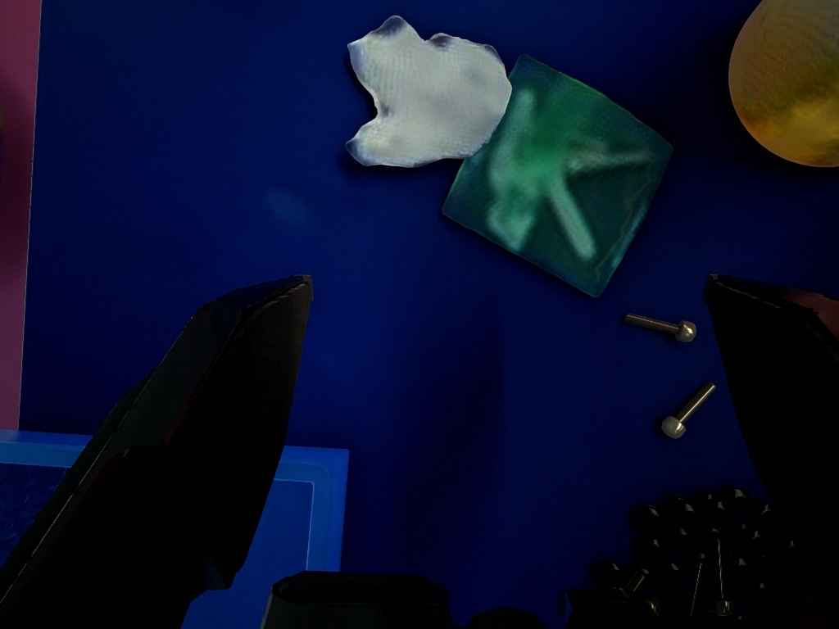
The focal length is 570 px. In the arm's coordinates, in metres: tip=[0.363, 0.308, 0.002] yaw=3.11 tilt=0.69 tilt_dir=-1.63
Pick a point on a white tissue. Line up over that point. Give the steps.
White tissue: pixel (432, 101)
Spot straight below the gripper: (479, 318)
Gap right in the image ≈ -0.015 m
Gap up in the image ≈ 0.064 m
Image right, in the arm's axes = (cos(yaw), sin(yaw)) = (cos(3.11), sin(3.11)) = (-1.000, 0.032)
Image up, in the arm's axes = (-sin(yaw), cos(yaw)) = (-0.032, -1.000)
Move = gap right * image right + gap up * image up = -0.015 * (-1.000, 0.032) + 0.064 * (-0.032, -1.000) = (0.013, -0.064) m
Target = tip + move = (0.363, 0.308) + (0.013, -0.064) = (0.376, 0.244) m
Length of the move = sqrt(0.013^2 + (-0.064)^2) = 0.065 m
Lined up before the move (within 0.02 m)? 0.065 >= 0.02, so no
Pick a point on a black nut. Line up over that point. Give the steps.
Black nut: pixel (745, 500)
Spot straight below the gripper: (479, 318)
Gap right in the image ≈ 0.076 m
Gap up in the image ≈ -0.053 m
Image right, in the arm's axes = (cos(yaw), sin(yaw)) = (cos(3.11), sin(3.11)) = (-1.000, 0.032)
Image up, in the arm's axes = (-sin(yaw), cos(yaw)) = (-0.032, -1.000)
Move = gap right * image right + gap up * image up = 0.076 * (-1.000, 0.032) + (-0.053) * (-0.032, -1.000) = (-0.074, 0.055) m
Target = tip + move = (0.363, 0.308) + (-0.074, 0.055) = (0.289, 0.363) m
Length of the move = sqrt((-0.074)^2 + 0.055^2) = 0.092 m
Lined up before the move (within 0.02 m)? 0.092 >= 0.02, so no
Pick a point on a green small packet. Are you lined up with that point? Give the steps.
Green small packet: pixel (522, 184)
Spot straight below the gripper: (479, 318)
Gap right in the image ≈ 0.012 m
Gap up in the image ≈ 0.040 m
Image right, in the arm's axes = (cos(yaw), sin(yaw)) = (cos(3.11), sin(3.11)) = (-1.000, 0.032)
Image up, in the arm's axes = (-sin(yaw), cos(yaw)) = (-0.032, -1.000)
Move = gap right * image right + gap up * image up = 0.012 * (-1.000, 0.032) + 0.040 * (-0.032, -1.000) = (-0.013, -0.040) m
Target = tip + move = (0.363, 0.308) + (-0.013, -0.040) = (0.350, 0.268) m
Length of the move = sqrt((-0.013)^2 + (-0.040)^2) = 0.042 m
Lined up (within 0.02 m)? 0.042 >= 0.02, so no
